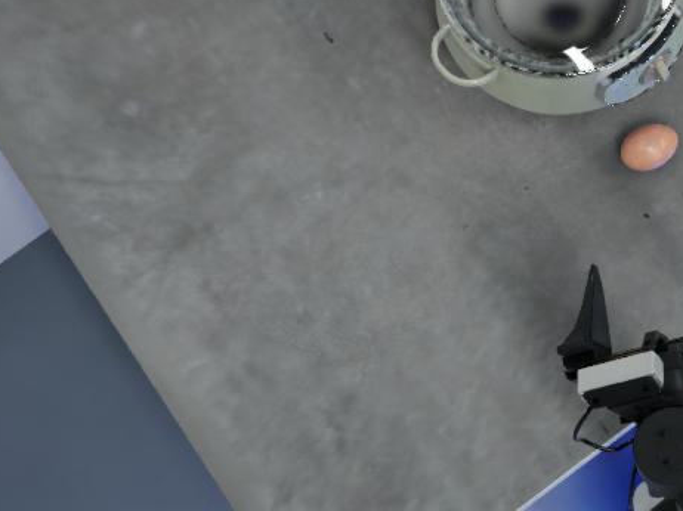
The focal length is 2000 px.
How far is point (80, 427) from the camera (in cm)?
269.9
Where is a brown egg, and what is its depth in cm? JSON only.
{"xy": [648, 151], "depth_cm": 193.8}
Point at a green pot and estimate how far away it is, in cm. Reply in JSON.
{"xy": [611, 81], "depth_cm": 188.7}
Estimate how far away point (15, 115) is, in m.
2.047
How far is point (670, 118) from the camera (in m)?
1.989
